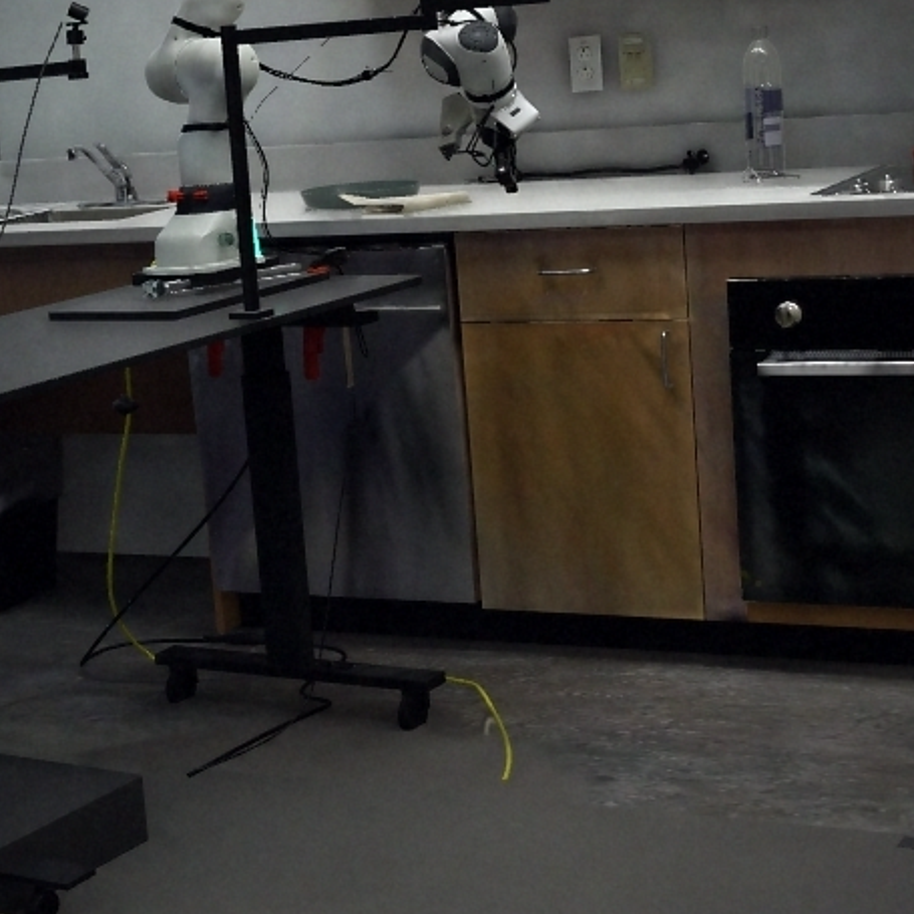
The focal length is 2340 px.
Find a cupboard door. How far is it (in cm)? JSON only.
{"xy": [565, 513], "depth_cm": 444.7}
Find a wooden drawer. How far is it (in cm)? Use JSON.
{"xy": [595, 286], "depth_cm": 431.8}
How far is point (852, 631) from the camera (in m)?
4.312
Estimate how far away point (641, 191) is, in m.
4.521
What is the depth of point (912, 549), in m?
4.116
